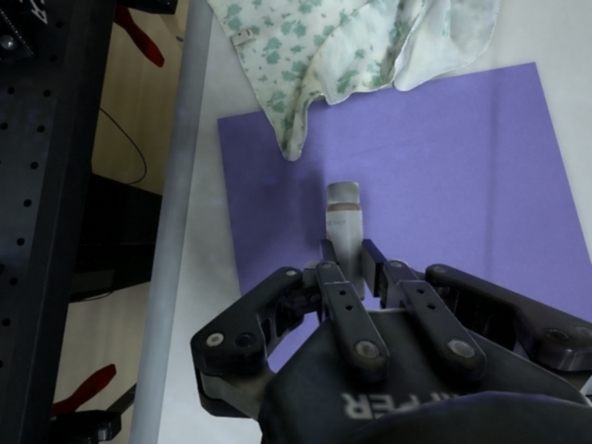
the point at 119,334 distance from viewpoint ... 941 mm
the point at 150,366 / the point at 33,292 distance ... 114 mm
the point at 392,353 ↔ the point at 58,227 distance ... 267 mm
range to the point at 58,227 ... 208 mm
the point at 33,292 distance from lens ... 192 mm
